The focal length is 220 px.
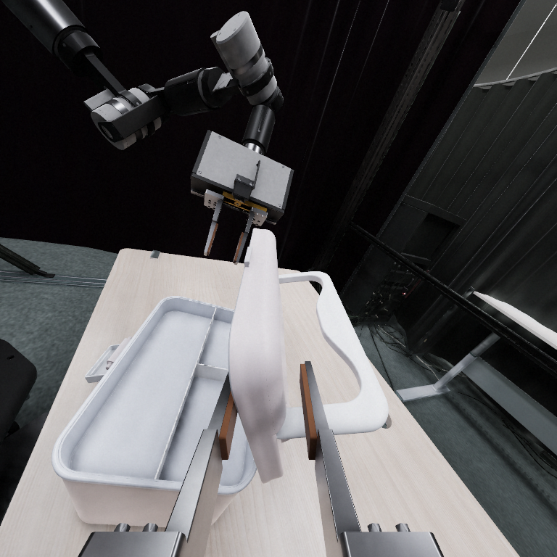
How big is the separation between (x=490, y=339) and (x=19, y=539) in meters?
1.789

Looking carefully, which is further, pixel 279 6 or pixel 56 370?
pixel 279 6

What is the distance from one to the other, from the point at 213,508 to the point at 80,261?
5.928 feet

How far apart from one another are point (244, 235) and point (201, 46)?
1548 mm

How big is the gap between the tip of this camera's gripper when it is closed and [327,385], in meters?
0.366

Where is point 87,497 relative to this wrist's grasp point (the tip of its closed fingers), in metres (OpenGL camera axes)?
(-0.148, -0.114, -0.033)

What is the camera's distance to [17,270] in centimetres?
117.7

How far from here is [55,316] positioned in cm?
103.3

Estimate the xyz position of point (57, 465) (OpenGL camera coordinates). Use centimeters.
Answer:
(-15.4, -13.1, -15.2)

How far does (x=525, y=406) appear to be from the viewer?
3.828 feet

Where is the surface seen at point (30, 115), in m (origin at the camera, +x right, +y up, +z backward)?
(-1.316, 0.865, -1.162)

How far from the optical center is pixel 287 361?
0.469 metres

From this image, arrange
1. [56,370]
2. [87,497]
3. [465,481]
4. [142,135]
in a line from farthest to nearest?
[465,481], [56,370], [142,135], [87,497]

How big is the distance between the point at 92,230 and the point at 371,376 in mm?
1945

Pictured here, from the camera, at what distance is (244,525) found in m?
0.248

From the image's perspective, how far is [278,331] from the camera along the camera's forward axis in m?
0.128

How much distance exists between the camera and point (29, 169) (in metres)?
1.255

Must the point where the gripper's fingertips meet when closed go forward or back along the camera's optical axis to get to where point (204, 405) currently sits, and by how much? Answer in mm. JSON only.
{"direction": "forward", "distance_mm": 101}

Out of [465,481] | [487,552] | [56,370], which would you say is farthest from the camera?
[465,481]

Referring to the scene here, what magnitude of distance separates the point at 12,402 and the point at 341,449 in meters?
0.728

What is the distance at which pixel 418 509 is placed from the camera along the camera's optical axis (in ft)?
1.051

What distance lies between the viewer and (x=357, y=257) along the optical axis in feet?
5.852

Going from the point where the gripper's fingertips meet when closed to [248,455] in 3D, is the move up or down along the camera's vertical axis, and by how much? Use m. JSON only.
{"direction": "down", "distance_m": 0.109}

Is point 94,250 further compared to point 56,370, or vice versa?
point 94,250

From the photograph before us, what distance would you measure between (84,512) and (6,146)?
1878 millimetres

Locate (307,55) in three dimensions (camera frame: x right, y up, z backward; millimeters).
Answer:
(174, 1352, -1325)
